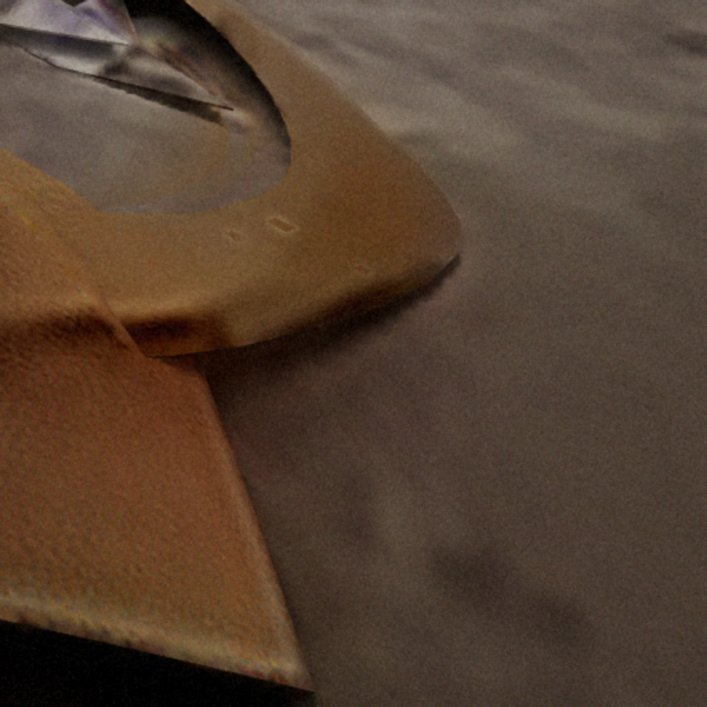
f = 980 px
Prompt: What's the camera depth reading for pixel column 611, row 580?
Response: ~169 mm.

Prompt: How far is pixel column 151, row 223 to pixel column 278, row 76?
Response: ~113 mm.

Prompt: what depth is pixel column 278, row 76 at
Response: ~301 mm.

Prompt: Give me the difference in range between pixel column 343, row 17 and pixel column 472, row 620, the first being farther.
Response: ~228 mm.

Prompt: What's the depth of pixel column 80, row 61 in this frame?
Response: ~327 mm.

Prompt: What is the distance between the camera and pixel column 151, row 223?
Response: ~205 mm.

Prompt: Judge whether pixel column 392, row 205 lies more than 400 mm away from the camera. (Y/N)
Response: N.

